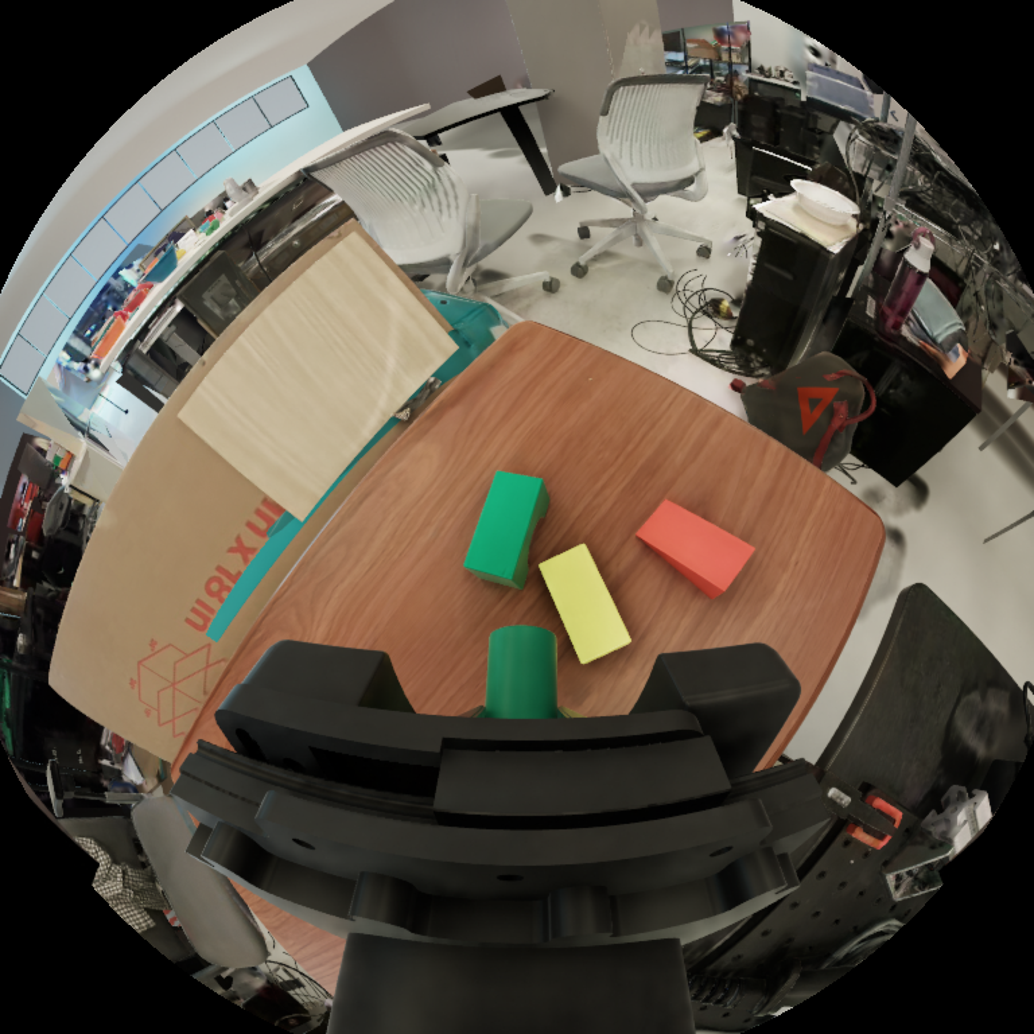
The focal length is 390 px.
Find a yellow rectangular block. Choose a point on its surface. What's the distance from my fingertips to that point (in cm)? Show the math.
Where the fingertips would meet: at (518, 714), depth ≈ 14.6 cm
Yellow rectangular block: at (574, 582), depth ≈ 20.5 cm
Ahead = object depth − fingertip depth = 20.5 − 14.6 = 5.9 cm
Right of the fingertips ≈ 3.0 cm
Down from the fingertips ≈ -4.6 cm
Distance = √(ahead² + right² + down²) = √(5.9² + 3.0² + (-4.6)²) = 8.1 cm
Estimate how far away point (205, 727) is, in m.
0.24
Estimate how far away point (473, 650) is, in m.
0.22
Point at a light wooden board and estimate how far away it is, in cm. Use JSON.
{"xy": [326, 377], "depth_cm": 28.7}
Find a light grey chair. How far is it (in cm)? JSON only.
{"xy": [426, 221], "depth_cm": 78.0}
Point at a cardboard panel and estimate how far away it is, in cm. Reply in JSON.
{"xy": [183, 545], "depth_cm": 25.5}
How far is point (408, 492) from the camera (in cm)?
27.0
